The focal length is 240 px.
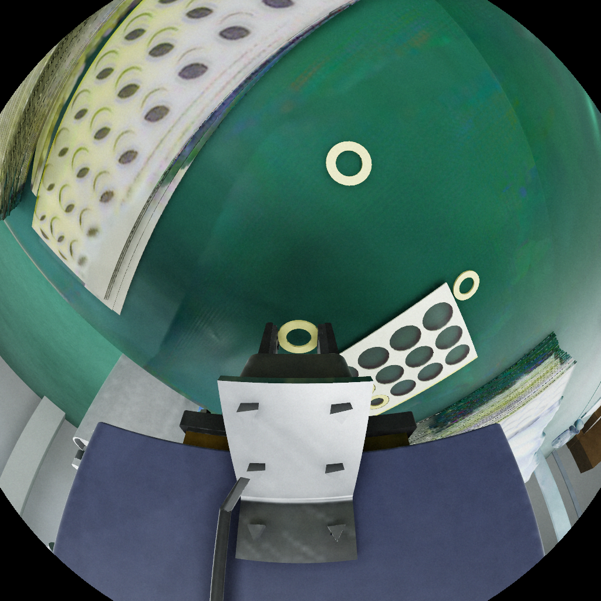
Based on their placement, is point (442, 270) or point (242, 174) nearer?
point (242, 174)

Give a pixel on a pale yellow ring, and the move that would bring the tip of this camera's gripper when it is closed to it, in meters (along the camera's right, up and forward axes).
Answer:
(303,326), offset (0.002, 0.006, -0.006)

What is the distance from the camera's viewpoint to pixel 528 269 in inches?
5.41

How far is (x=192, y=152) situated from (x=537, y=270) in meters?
0.27

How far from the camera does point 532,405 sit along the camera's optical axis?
0.17 m

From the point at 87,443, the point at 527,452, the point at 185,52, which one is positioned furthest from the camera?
the point at 527,452

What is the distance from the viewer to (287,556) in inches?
1.26

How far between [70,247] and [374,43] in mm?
233

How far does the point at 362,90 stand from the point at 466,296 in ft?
0.49

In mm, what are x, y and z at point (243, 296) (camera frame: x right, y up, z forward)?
(-36, 3, 151)

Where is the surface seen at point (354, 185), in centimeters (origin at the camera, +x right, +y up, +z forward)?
(2.8, 6.0, 11.6)

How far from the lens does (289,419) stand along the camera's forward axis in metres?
0.04

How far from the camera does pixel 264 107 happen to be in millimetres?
93

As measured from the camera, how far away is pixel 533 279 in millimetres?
142

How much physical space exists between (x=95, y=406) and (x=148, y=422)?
0.272 feet

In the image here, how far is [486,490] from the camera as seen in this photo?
39 millimetres

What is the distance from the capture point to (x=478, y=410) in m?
0.20

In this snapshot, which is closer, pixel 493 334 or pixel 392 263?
pixel 392 263
